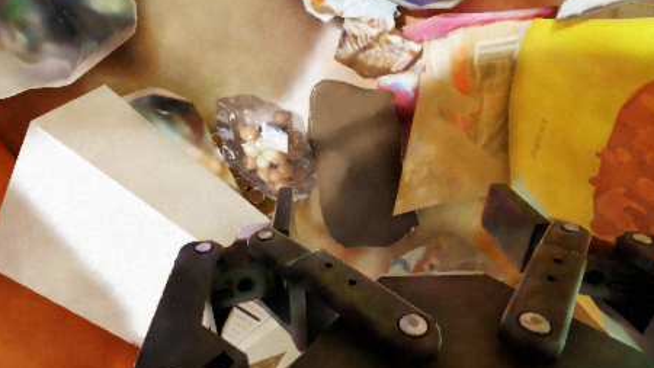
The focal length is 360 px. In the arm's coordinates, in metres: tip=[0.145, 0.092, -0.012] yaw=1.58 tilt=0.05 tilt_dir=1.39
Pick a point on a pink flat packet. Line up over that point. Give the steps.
Pink flat packet: at (443, 24)
Where the gripper would land: (362, 147)
Offset right in the image ≈ 0.047 m
Offset up in the image ≈ 0.070 m
Image right, in the arm's axes = (cos(yaw), sin(yaw)) = (cos(1.58), sin(1.58)) = (-0.009, 1.000)
Image up, in the arm's axes = (-sin(yaw), cos(yaw)) = (-1.000, -0.009)
Move = offset right × image right + offset up × image up = 0.047 × (-0.009, 1.000) + 0.070 × (-1.000, -0.009) = (-0.070, 0.046) m
Target = tip + move = (0.145, 0.092) + (-0.070, 0.046) = (0.075, 0.138) m
Length of the move = √((-0.070)² + 0.046²) = 0.084 m
Lined up before moving (within 0.02 m)? 0.084 ≥ 0.02, so no
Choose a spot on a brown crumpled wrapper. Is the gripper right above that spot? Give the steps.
Brown crumpled wrapper: at (365, 47)
Where the gripper would land: (362, 147)
Offset right in the image ≈ -0.002 m
Offset up in the image ≈ 0.060 m
Image right, in the arm's axes = (cos(yaw), sin(yaw)) = (cos(1.58), sin(1.58)) = (-0.009, 1.000)
Image up, in the arm's axes = (-sin(yaw), cos(yaw)) = (-1.000, -0.009)
Move = offset right × image right + offset up × image up = -0.002 × (-0.009, 1.000) + 0.060 × (-1.000, -0.009) = (-0.060, -0.003) m
Target = tip + move = (0.145, 0.092) + (-0.060, -0.003) = (0.085, 0.089) m
Length of the move = √((-0.060)² + (-0.003)²) = 0.060 m
Lined up (within 0.02 m)? 0.060 ≥ 0.02, so no
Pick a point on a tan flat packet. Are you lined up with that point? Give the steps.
Tan flat packet: at (471, 162)
Where the gripper would land: (362, 147)
Offset right in the image ≈ 0.073 m
Offset up in the image ≈ -0.012 m
Image right, in the arm's axes = (cos(yaw), sin(yaw)) = (cos(1.58), sin(1.58)) = (-0.009, 1.000)
Image up, in the arm's axes = (-sin(yaw), cos(yaw)) = (-1.000, -0.009)
Move = offset right × image right + offset up × image up = 0.073 × (-0.009, 1.000) + (-0.012) × (-1.000, -0.009) = (0.011, 0.073) m
Target = tip + move = (0.145, 0.092) + (0.011, 0.073) = (0.156, 0.165) m
Length of the move = √(0.011² + 0.073²) = 0.074 m
Lined up (within 0.02 m)? 0.074 ≥ 0.02, so no
